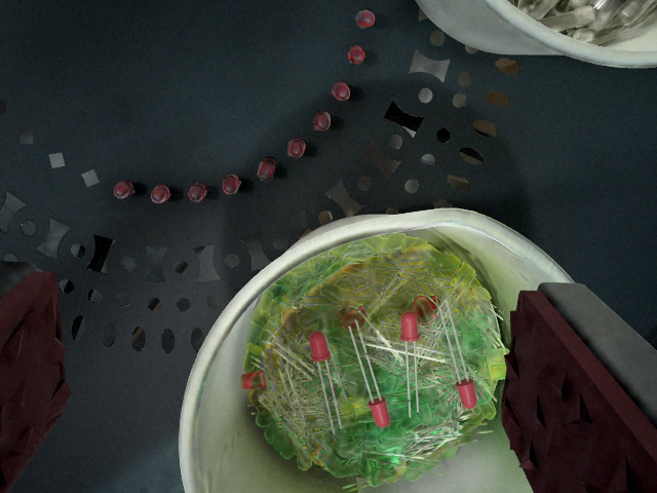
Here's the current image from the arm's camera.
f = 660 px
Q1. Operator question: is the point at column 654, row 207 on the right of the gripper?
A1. yes

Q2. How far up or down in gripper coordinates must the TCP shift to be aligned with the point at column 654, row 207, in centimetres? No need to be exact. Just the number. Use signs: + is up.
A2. -3

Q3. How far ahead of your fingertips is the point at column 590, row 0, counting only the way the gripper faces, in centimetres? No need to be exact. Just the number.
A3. 13

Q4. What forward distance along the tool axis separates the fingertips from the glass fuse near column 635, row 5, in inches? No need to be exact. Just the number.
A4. 5

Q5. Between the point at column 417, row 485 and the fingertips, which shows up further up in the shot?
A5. the fingertips

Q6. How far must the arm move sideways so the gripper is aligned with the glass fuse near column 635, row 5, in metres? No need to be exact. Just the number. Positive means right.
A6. +0.09

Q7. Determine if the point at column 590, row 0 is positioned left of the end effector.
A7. no

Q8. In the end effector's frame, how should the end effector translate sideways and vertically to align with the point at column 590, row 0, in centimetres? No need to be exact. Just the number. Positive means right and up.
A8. [+8, +4]

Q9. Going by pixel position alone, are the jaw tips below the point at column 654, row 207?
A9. yes

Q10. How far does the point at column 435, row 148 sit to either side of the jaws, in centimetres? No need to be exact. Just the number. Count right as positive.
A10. +4

